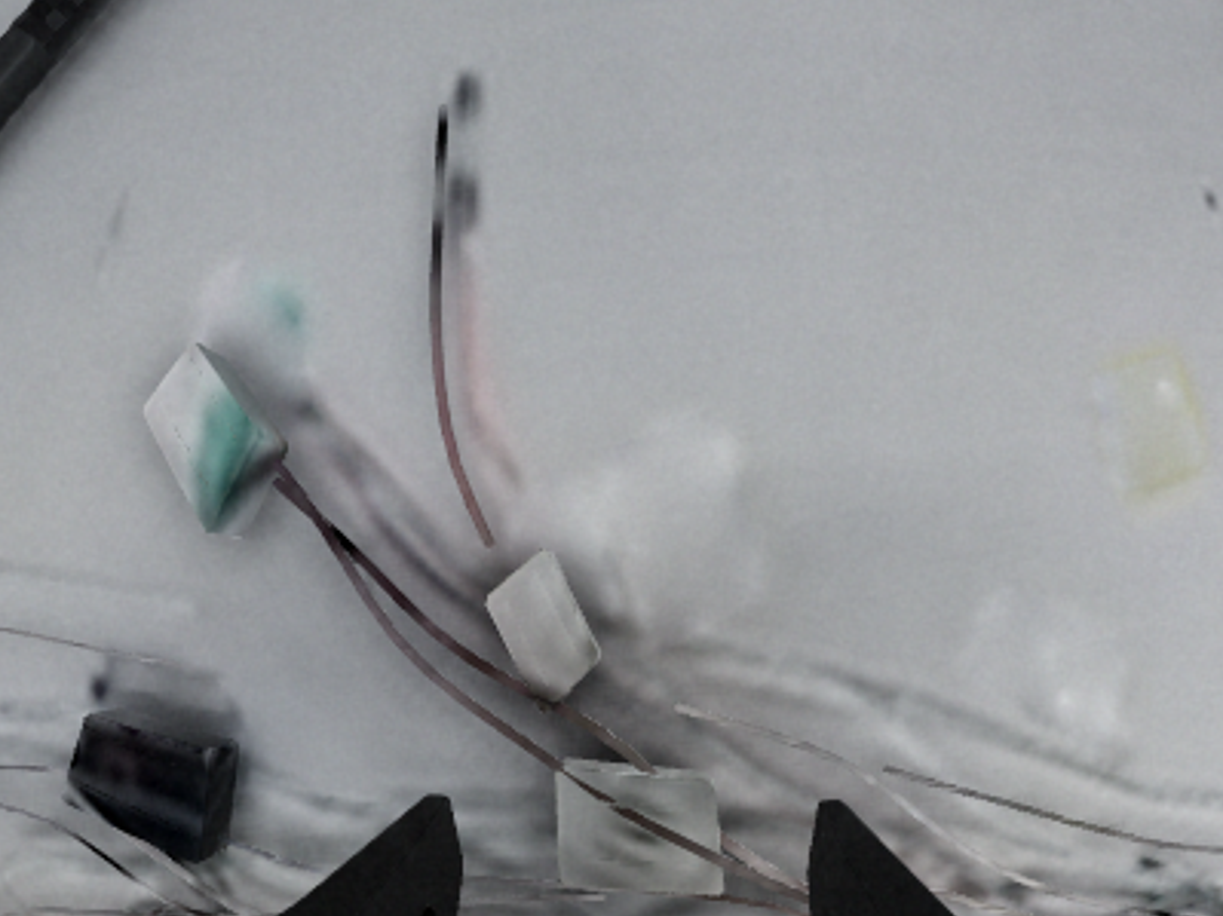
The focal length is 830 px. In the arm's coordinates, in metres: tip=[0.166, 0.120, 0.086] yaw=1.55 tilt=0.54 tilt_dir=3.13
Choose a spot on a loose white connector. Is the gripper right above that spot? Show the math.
Loose white connector: at (663, 798)
Spot straight below the gripper: (639, 793)
Offset right in the image: about 0.004 m
Offset up in the image: about -0.001 m
Image right, in the arm's axes = (cos(yaw), sin(yaw)) = (cos(1.55), sin(1.55)) = (0.021, 1.000)
Image up, in the arm's axes = (-sin(yaw), cos(yaw)) = (-1.000, 0.021)
Move = offset right * image right + offset up * image up = 0.004 * (0.021, 1.000) + (-0.001) * (-1.000, 0.021) = (0.001, 0.004) m
New position = tip + move = (0.166, 0.120) + (0.001, 0.004) = (0.167, 0.124) m
Distance to move = sqrt(0.001^2 + 0.004^2) = 0.004 m
Lined up (within 0.02 m)? 0.004 < 0.02, so yes
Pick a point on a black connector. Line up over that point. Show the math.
Black connector: at (105, 779)
Spot straight below the gripper: (639, 793)
Offset right in the image: about -0.100 m
Offset up in the image: about -0.005 m
Image right, in the arm's axes = (cos(yaw), sin(yaw)) = (cos(1.55), sin(1.55)) = (0.021, 1.000)
Image up, in the arm's axes = (-sin(yaw), cos(yaw)) = (-1.000, 0.021)
Move = offset right * image right + offset up * image up = -0.100 * (0.021, 1.000) + (-0.005) * (-1.000, 0.021) = (0.003, -0.100) m
New position = tip + move = (0.166, 0.120) + (0.003, -0.100) = (0.169, 0.020) m
Distance to move = sqrt(0.003^2 + (-0.100)^2) = 0.100 m
Lined up to begin with (within 0.02 m)? 0.100 >= 0.02, so no
